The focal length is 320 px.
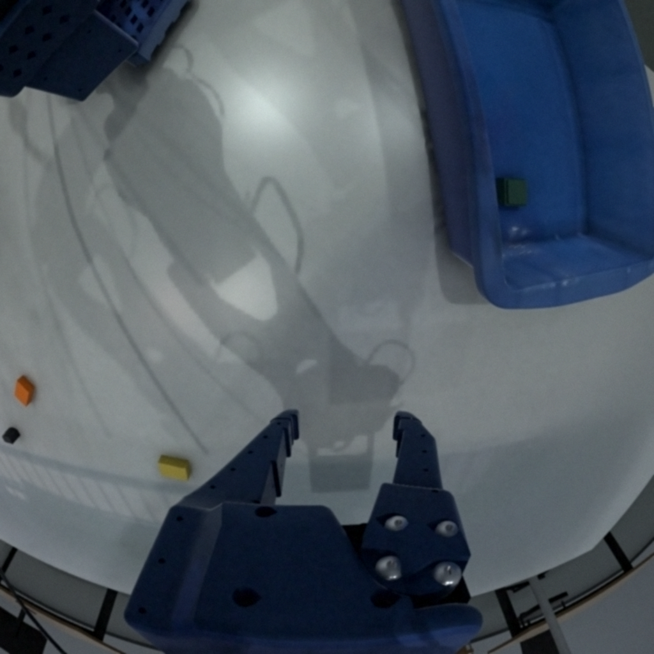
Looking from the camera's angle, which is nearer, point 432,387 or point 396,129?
point 396,129

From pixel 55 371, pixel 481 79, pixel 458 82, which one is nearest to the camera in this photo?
pixel 458 82

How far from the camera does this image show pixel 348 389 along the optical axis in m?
0.206

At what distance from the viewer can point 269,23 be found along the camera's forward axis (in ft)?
0.385

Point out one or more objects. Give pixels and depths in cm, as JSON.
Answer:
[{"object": "green toy brick", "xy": [506, 194], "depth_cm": 14.9}, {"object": "yellow toy brick", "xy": [177, 469], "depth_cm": 21.8}]

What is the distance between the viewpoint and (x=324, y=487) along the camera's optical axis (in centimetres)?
24.4

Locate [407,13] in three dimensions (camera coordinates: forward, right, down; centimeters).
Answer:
(11.1, 4.3, -16.8)

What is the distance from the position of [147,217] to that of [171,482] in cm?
21.6

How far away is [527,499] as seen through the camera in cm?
28.4

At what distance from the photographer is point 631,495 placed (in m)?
0.355

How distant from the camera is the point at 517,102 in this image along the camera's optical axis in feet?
0.444

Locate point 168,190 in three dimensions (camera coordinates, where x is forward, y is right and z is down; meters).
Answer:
(0.151, -0.086, -0.074)

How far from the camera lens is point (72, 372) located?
0.628ft

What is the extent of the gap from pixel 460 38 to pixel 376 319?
0.496 ft

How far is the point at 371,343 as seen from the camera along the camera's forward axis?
19.4 cm

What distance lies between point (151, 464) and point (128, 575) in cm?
34.0

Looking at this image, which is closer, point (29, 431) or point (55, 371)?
point (55, 371)

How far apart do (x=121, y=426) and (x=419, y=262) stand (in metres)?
0.246
